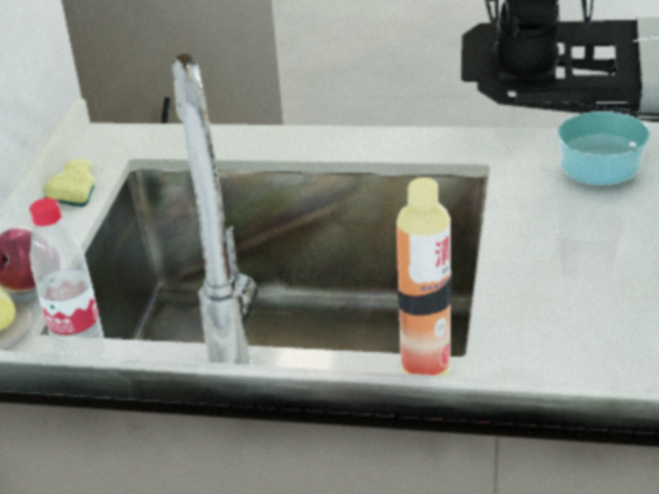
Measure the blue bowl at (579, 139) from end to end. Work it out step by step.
Real span ≈ 10.0 cm
Edges: (560, 148), (645, 148)
Span in the image = 645 − 560 = 85 px
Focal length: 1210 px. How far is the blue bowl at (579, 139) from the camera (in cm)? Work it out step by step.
Depth = focal length × real span ÷ span in the image = 1210 × 10.0 ÷ 85 = 142.4 cm
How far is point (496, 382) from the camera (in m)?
1.191
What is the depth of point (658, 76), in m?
1.638
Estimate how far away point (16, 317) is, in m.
1.426
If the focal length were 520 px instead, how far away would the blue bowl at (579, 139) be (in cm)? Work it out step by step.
Depth = focal length × real span ÷ span in the image = 520 × 10.0 ÷ 85 = 61.2 cm
